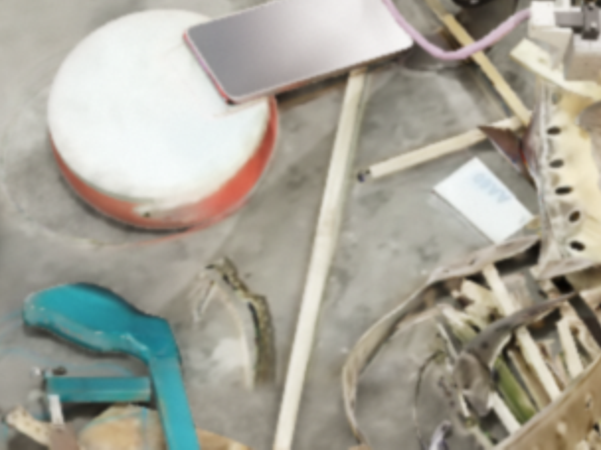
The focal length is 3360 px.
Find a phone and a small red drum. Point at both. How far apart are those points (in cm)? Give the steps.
Phone: at (244, 40), depth ~ 257.8 cm
Small red drum: at (163, 111), depth ~ 256.3 cm
Difference in the image plane ~ 8.2 cm
Depth difference = 257.8 - 256.3 = 1.5 cm
Distance = sqrt(difference in the image plane**2 + depth difference**2) = sqrt(8.2**2 + 1.5**2) = 8.3 cm
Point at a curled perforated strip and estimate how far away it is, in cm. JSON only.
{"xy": [592, 383], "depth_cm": 237.7}
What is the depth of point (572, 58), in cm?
233.1
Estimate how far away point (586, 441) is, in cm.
241.5
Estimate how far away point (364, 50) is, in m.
2.608
